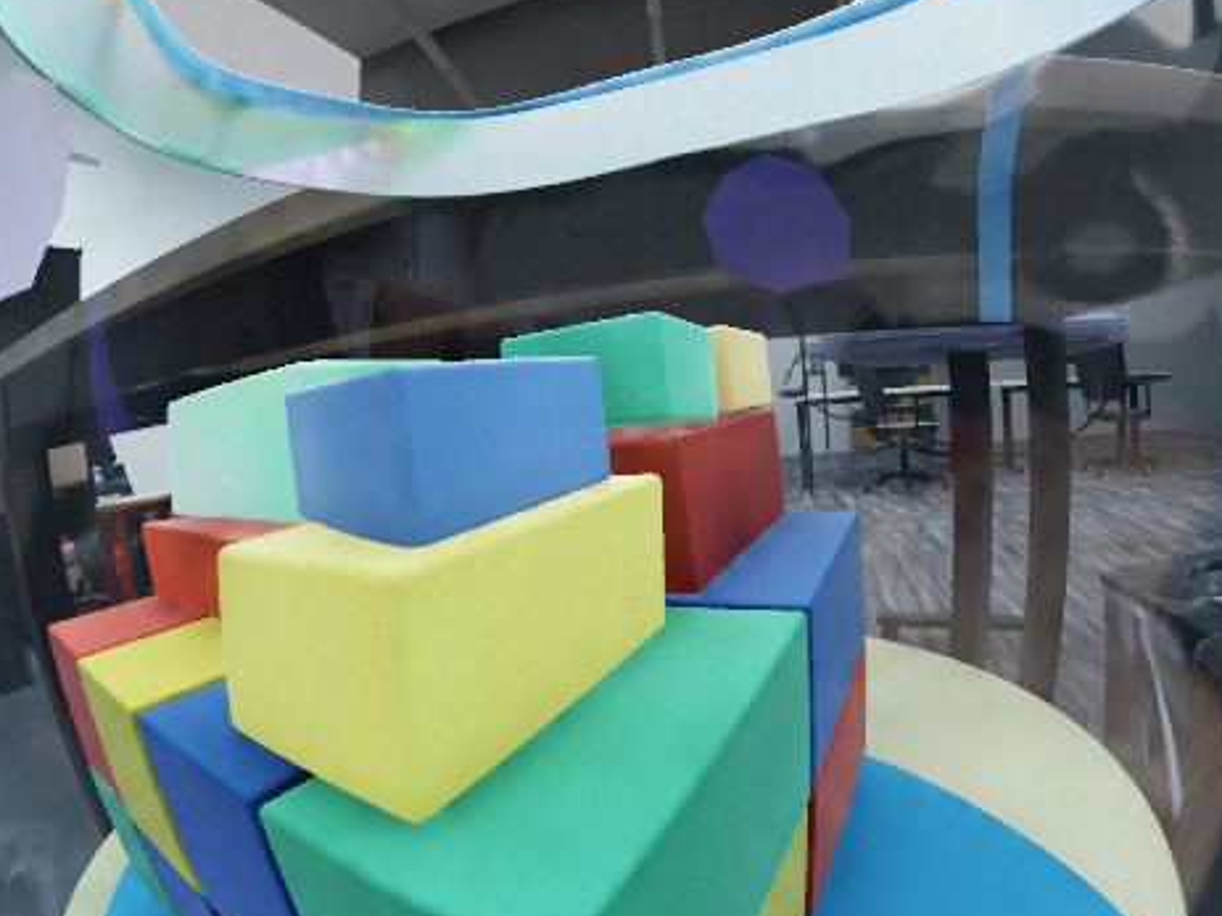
**Question:** Ignore everything else; how wide is the blue block at (384,463)? Report lengths in cm.
**Answer:** 1.8 cm

**Question:** Guess how far the yellow block at (339,661) is from the lens.
[a] 5.5 cm
[b] 0.9 cm
[c] 3.0 cm
[d] 1.6 cm
**Answer:** a

**Question:** Roughly how far is the blue block at (384,463) from the green block at (642,793) in the actual scene?
[a] 6.6 cm
[b] 4.0 cm
[c] 10.9 cm
[d] 2.4 cm
**Answer:** b

**Question:** Estimate the camera's range to the blue block at (384,463).
[a] 6.0 cm
[b] 13.2 cm
**Answer:** a

